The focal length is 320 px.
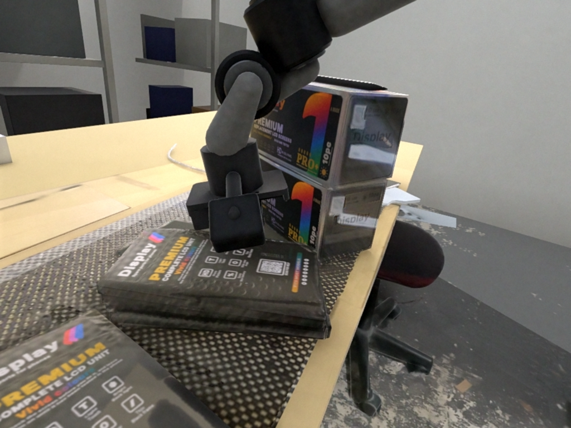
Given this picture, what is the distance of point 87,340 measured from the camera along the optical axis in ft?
0.833

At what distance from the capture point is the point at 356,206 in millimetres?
393

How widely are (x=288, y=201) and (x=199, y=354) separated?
218 mm

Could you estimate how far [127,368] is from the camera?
0.235 meters

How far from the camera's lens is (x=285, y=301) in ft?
0.844

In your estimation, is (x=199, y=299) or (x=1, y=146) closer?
(x=199, y=299)

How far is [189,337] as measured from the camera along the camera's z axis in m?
0.280

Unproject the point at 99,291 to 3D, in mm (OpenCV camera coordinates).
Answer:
(-147, 61, 254)

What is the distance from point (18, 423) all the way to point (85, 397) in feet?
0.113

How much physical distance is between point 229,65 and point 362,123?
0.493 feet

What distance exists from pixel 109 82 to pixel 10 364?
53.86 inches

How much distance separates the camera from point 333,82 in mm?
389

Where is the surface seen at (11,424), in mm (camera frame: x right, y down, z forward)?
(-164, 126, 193)

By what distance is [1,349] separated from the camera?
250mm

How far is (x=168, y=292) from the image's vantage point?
0.829 ft

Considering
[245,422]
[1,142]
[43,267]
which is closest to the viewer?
[245,422]

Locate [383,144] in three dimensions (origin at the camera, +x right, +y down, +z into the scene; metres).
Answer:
(0.115, -0.081, 0.376)

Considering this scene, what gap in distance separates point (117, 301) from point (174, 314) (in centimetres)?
4.6

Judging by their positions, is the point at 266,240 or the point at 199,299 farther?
the point at 266,240

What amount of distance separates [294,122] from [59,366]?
1.055 feet

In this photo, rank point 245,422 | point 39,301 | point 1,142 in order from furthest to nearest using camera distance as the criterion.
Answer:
point 1,142, point 39,301, point 245,422

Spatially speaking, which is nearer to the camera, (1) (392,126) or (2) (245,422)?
(2) (245,422)

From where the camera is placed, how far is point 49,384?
21.8 cm
